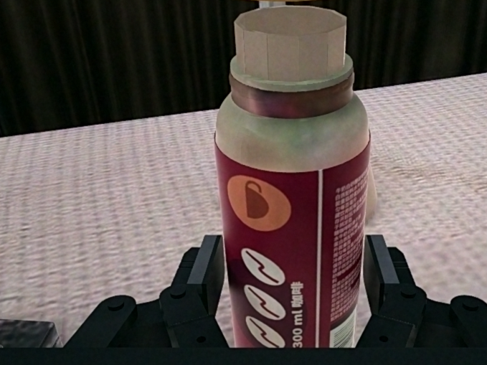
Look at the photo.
Would a 0.28 m advance of the TCP along its approach vector fall short of the point at <426, 168>? no
teleop check: sideways distance from claw to the point at <426, 168>? Use m. Digits only. Positive means right. 0.105
